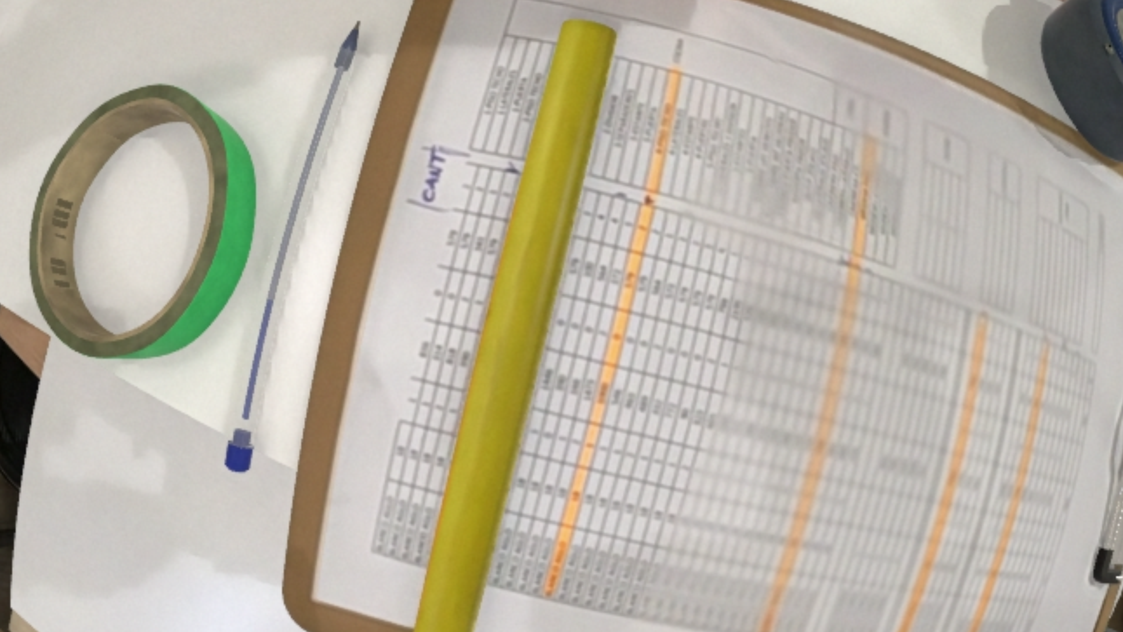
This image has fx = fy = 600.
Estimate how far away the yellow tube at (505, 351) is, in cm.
15.9
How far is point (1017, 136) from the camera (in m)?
0.15
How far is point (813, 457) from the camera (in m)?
0.15
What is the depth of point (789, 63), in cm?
15.7
